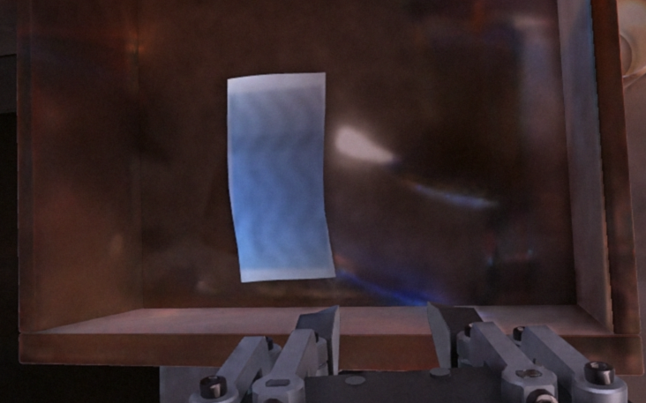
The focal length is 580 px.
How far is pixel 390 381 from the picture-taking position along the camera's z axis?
13.6 centimetres

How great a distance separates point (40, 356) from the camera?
34.1 centimetres

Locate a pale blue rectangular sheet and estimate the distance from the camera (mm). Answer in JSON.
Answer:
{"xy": [294, 229], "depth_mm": 410}

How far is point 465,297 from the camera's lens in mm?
381

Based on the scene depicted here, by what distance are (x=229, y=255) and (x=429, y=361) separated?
0.196 metres

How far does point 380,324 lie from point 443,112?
0.156 m

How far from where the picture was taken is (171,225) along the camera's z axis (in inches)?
17.49

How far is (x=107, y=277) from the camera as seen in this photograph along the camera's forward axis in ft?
1.341

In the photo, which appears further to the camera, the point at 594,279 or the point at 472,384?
the point at 594,279

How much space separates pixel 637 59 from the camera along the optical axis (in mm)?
831

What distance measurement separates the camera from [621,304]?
0.257 metres

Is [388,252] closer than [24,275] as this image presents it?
No

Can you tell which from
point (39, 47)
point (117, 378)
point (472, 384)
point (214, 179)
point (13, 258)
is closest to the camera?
point (472, 384)

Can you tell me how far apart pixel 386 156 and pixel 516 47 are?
111mm

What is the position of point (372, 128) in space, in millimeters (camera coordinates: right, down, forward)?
(35, -51, 404)

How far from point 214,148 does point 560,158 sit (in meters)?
0.243

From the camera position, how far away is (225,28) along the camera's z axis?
0.439m

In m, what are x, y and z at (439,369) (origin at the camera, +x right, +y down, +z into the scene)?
(0.028, 0.040, 0.138)
